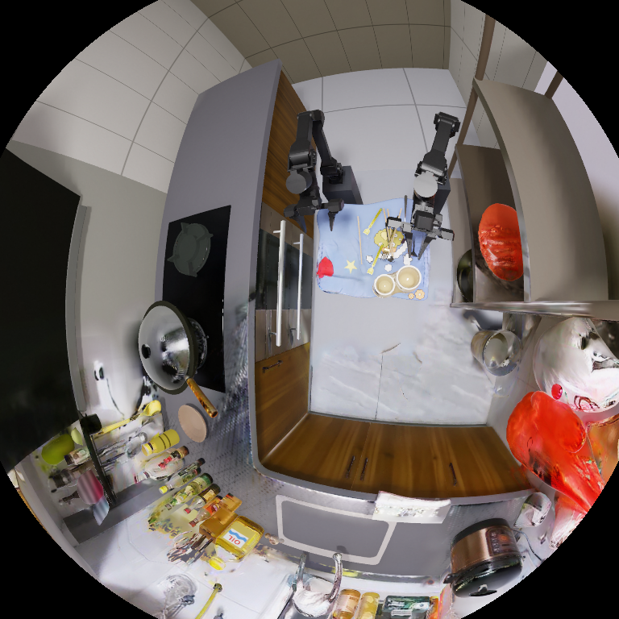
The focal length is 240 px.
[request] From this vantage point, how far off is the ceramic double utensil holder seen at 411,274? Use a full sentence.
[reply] The depth of the ceramic double utensil holder seen at 411,274 is 870 millimetres.
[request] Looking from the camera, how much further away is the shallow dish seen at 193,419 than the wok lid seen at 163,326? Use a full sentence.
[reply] From the camera, the shallow dish seen at 193,419 is more distant than the wok lid seen at 163,326 by 213 millimetres.
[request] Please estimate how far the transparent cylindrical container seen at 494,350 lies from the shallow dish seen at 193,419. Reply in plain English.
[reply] Straight-line distance, the transparent cylindrical container seen at 494,350 to the shallow dish seen at 193,419: 1598 millimetres.
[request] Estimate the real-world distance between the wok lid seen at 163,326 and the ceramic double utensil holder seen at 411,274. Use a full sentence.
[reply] The actual distance between the wok lid seen at 163,326 and the ceramic double utensil holder seen at 411,274 is close to 936 millimetres.
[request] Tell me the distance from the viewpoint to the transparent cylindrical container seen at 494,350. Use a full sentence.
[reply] The distance between the lens and the transparent cylindrical container seen at 494,350 is 1035 millimetres.
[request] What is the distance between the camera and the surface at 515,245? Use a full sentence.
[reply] The image puts the surface at 515,245 at a depth of 700 millimetres.
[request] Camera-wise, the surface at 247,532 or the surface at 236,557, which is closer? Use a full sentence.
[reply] Of the surface at 247,532 and the surface at 236,557, the lower depth value goes to the surface at 236,557.
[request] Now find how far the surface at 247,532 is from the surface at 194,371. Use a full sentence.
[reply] The vector from the surface at 194,371 to the surface at 247,532 has a length of 862 millimetres.
